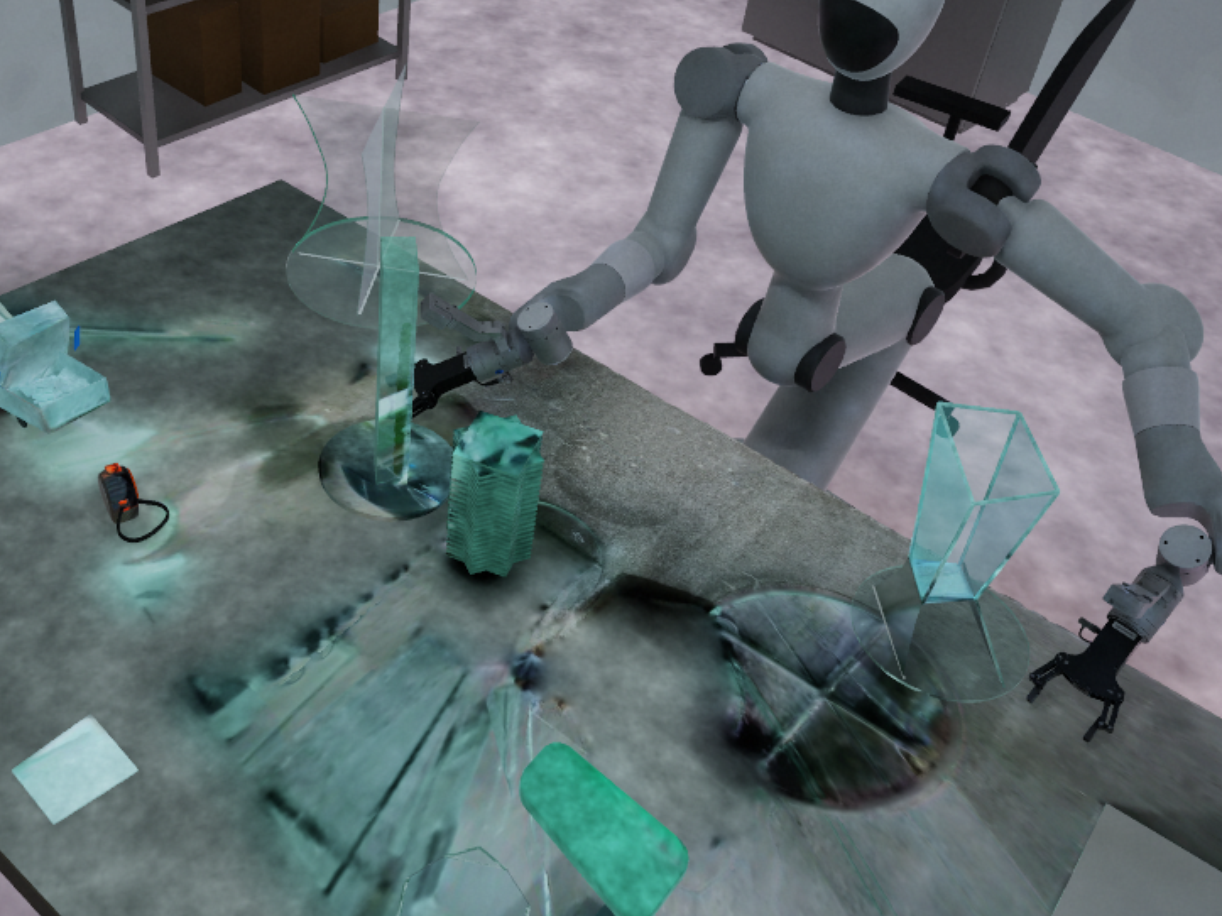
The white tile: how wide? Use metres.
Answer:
about 0.11 m
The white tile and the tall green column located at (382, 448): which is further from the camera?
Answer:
the tall green column
